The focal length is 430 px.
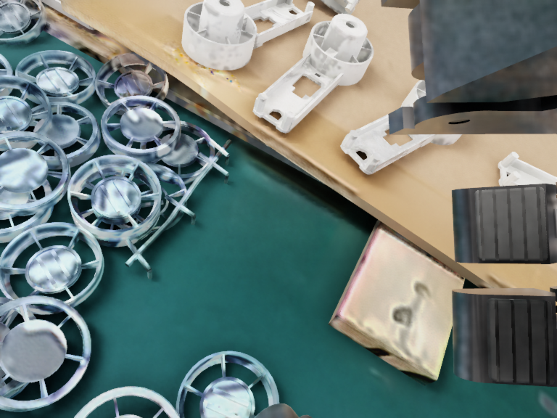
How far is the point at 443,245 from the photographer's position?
211 mm

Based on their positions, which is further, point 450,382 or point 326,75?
point 326,75

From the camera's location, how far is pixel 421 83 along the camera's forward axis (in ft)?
0.826

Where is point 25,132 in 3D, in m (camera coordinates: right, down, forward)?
(-0.116, -0.035, 0.199)

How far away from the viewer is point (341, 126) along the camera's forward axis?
0.762ft

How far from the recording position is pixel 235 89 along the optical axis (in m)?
0.227

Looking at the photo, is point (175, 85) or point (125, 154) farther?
point (175, 85)

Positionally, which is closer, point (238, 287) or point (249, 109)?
point (238, 287)

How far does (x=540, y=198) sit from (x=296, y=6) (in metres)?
0.221

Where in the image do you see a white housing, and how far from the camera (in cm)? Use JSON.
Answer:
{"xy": [339, 48], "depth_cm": 24.0}

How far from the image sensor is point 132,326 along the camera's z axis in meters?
0.181

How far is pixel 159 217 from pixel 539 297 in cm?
16.2

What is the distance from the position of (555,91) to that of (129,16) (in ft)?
0.775

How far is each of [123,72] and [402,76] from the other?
6.84 inches

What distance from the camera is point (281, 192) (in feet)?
0.781

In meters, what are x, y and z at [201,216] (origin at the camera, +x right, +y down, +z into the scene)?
(-0.039, 0.004, 0.218)

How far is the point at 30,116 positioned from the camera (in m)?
0.214

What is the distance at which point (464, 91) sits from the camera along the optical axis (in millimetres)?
51
